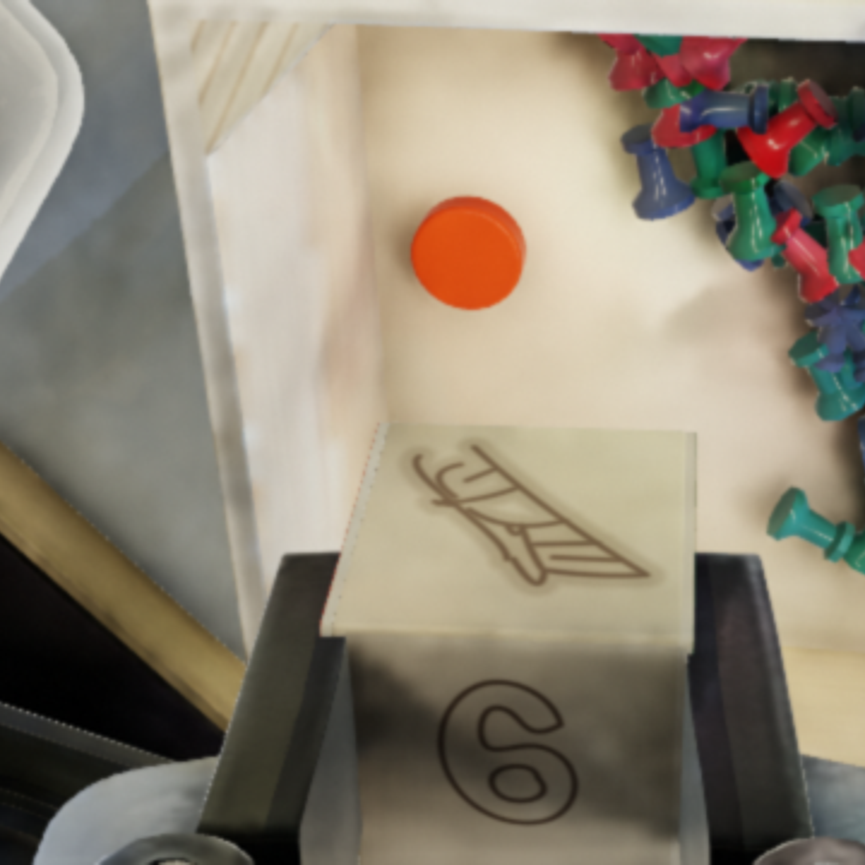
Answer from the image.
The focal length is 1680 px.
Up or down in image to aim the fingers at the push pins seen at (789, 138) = Up
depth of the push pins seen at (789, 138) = 8.4 inches
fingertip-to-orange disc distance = 3.7 inches
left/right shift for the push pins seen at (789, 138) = 1.3 inches right
